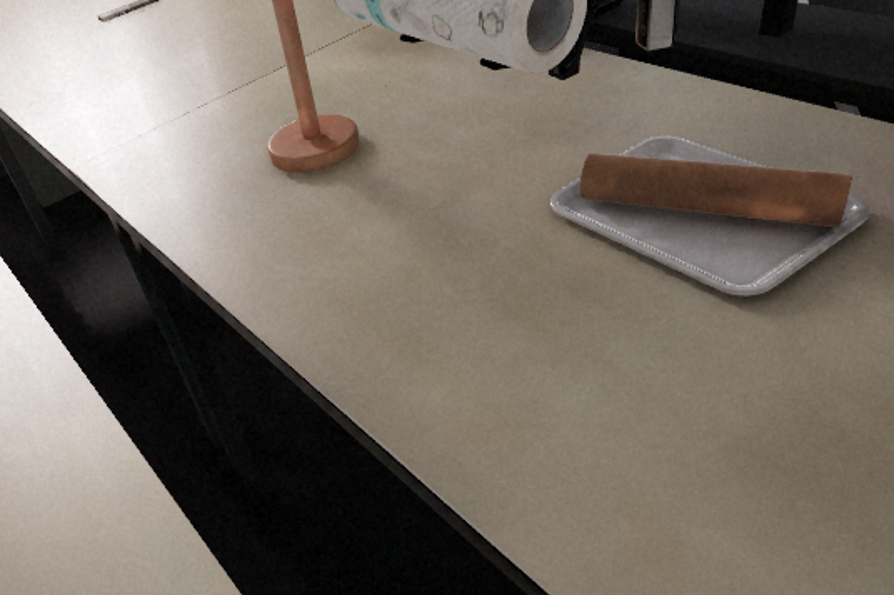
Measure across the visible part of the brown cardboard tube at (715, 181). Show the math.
True span ≈ 4.9 cm
Edge pixels: (713, 213), (717, 163)
Apparent span = sqrt((717 - 713)^2 + (213 - 163)^2) = 50 px
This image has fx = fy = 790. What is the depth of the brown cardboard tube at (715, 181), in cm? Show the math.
Depth = focal length * true span / apparent span = 790 * 4.9 / 50 = 77.4 cm
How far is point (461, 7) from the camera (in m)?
0.61
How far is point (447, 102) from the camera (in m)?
1.13
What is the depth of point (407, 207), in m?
0.95
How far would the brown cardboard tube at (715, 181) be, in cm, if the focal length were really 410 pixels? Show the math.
Depth = focal length * true span / apparent span = 410 * 4.9 / 50 = 40.2 cm
